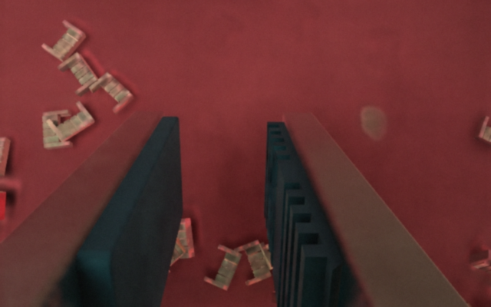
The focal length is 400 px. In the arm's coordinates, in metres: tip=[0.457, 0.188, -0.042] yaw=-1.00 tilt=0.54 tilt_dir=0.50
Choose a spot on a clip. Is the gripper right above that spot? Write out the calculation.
Clip: at (485, 134)
Spot straight below the gripper: (220, 187)
Gap right in the image ≈ 0.088 m
Gap up in the image ≈ 0.018 m
Image right, in the arm's axes = (cos(yaw), sin(yaw)) = (cos(-1.00), sin(-1.00)) = (0.540, -0.841)
Image up, in the arm's axes = (-sin(yaw), cos(yaw)) = (0.841, 0.540)
Move = gap right × image right + gap up × image up = 0.088 × (0.540, -0.841) + 0.018 × (0.841, 0.540) = (0.063, -0.064) m
Target = tip + move = (0.457, 0.188) + (0.063, -0.064) = (0.520, 0.124) m
Length of the move = √(0.063² + (-0.064)²) = 0.090 m
Lined up (within 0.02 m)? 0.090 ≥ 0.02, so no
